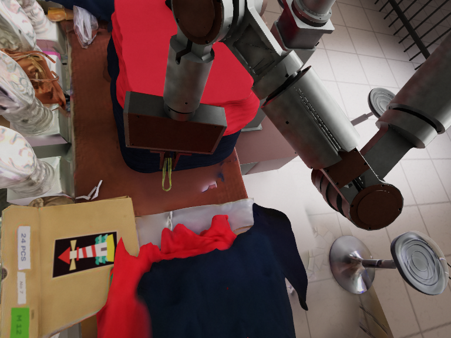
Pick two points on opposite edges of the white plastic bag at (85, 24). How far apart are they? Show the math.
Actual span ≈ 9.2 cm
Edges: (75, 27), (98, 21)
Span in pixels = sqrt((98 - 75)^2 + (27 - 21)^2) = 24 px
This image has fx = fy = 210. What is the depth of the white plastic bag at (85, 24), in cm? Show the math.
Distance from the camera = focal length * actual span / span in pixels = 210 * 9.2 / 24 = 80.5 cm
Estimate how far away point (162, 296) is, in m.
0.512
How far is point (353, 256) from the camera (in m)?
1.465
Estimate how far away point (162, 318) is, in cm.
48.2
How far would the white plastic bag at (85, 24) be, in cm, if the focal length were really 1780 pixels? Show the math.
Distance from the camera = focal length * actual span / span in pixels = 1780 * 9.2 / 24 = 682.3 cm
